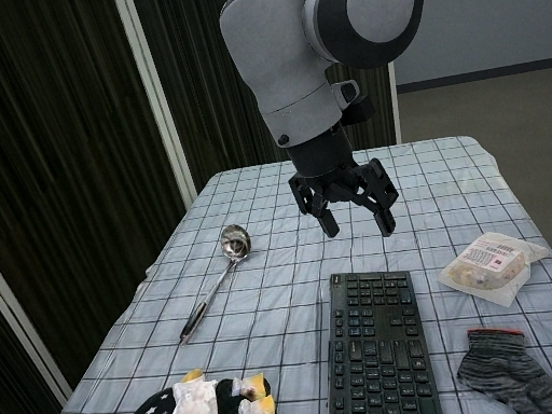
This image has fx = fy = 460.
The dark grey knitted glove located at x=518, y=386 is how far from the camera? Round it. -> 20 inches
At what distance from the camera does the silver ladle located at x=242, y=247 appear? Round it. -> 36 inches
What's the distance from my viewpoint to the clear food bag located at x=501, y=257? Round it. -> 26 inches
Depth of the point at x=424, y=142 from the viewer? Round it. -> 46 inches
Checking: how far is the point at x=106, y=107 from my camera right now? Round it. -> 48 inches
